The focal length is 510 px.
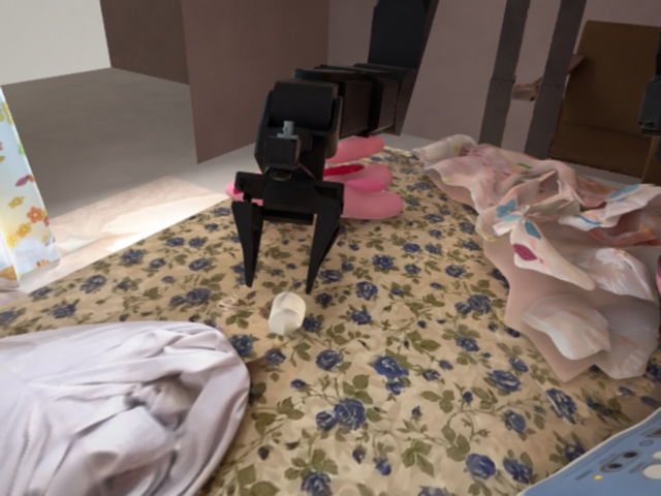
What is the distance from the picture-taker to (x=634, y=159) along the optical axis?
1.81 metres

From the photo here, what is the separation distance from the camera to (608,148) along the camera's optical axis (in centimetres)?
191.0

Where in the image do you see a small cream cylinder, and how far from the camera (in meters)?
[285,322], 0.469 meters

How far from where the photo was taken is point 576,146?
1.92m

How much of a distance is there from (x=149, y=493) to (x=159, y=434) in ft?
0.14

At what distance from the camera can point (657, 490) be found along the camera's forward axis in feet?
0.91

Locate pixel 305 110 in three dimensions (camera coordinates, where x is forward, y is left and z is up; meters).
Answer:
(0.487, 0.024, 0.132)

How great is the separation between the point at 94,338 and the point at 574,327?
0.42 meters

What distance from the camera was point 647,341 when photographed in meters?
0.48

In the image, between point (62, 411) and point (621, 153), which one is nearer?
point (62, 411)

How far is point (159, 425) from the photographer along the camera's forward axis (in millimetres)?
360

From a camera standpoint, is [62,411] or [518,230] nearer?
[62,411]

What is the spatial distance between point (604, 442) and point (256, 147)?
0.37 metres

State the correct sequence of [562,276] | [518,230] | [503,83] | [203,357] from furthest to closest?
1. [503,83]
2. [518,230]
3. [562,276]
4. [203,357]

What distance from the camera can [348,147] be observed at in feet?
2.28

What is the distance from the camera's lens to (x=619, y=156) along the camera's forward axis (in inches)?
72.09

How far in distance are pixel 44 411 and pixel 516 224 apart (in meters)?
0.46

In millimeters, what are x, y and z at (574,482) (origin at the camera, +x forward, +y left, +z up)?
(310, -149, -143)
